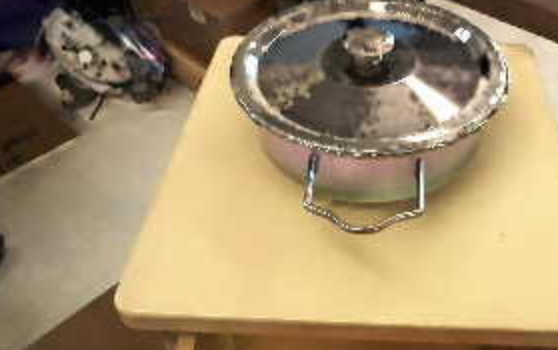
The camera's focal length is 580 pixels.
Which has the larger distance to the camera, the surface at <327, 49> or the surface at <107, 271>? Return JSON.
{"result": "surface at <107, 271>"}
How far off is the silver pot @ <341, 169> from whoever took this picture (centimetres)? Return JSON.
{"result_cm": 18.3}
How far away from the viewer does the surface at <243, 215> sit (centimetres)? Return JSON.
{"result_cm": 20.0}
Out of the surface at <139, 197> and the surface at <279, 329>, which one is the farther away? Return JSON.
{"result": "surface at <139, 197>"}
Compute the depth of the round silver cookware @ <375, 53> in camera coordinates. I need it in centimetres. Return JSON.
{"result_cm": 19.3}
